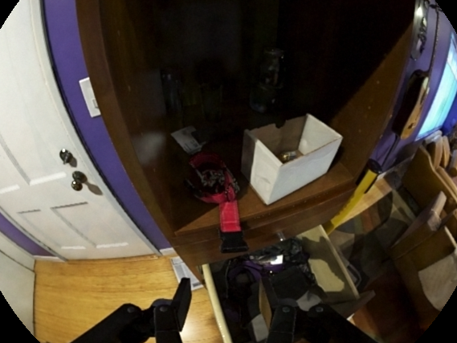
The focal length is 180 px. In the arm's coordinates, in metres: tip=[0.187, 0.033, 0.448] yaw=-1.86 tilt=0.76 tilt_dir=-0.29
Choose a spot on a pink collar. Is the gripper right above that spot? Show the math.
Pink collar: at (233, 228)
Going straight down, the gripper lands at: (226, 301)
Error right in the picture ≈ 0.008 m
Error up in the picture ≈ 0.084 m
Picture right, in the arm's axes = (cos(yaw), sin(yaw)) = (cos(-1.86), sin(-1.86)) = (-0.285, -0.958)
Picture up, in the arm's axes = (-sin(yaw), cos(yaw)) = (0.958, -0.285)
Move = error right × picture right + error up × picture up = 0.008 × (-0.285, -0.958) + 0.084 × (0.958, -0.285) = (0.078, -0.032) m
Goal = tip + move = (0.187, 0.033) + (0.078, -0.032) = (0.265, 0.001) m
Distance to move = √(0.078² + (-0.032)²) = 0.084 m
Lined up (within 0.02 m)? 0.084 ≥ 0.02, so no
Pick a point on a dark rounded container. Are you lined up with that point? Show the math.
Dark rounded container: at (260, 102)
Going straight down, the gripper lands at: (226, 301)
Error right in the picture ≈ 0.087 m
Error up in the picture ≈ 0.412 m
Picture right, in the arm's axes = (cos(yaw), sin(yaw)) = (cos(-1.86), sin(-1.86)) = (-0.285, -0.958)
Picture up, in the arm's axes = (-sin(yaw), cos(yaw)) = (0.958, -0.285)
Move = error right × picture right + error up × picture up = 0.087 × (-0.285, -0.958) + 0.412 × (0.958, -0.285) = (0.370, -0.201) m
Goal = tip + move = (0.187, 0.033) + (0.370, -0.201) = (0.557, -0.168) m
Distance to move = √(0.370² + (-0.201)²) = 0.421 m
Lined up (within 0.02 m)? 0.421 ≥ 0.02, so no
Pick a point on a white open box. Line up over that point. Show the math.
White open box: at (306, 142)
Going straight down, the gripper lands at: (226, 301)
Error right in the picture ≈ 0.152 m
Error up in the picture ≈ 0.239 m
Picture right, in the arm's axes = (cos(yaw), sin(yaw)) = (cos(-1.86), sin(-1.86)) = (-0.285, -0.958)
Picture up, in the arm's axes = (-sin(yaw), cos(yaw)) = (0.958, -0.285)
Move = error right × picture right + error up × picture up = 0.152 × (-0.285, -0.958) + 0.239 × (0.958, -0.285) = (0.186, -0.214) m
Goal = tip + move = (0.187, 0.033) + (0.186, -0.214) = (0.373, -0.181) m
Distance to move = √(0.186² + (-0.214)²) = 0.284 m
Lined up before moving (within 0.02 m)? 0.284 ≥ 0.02, so no
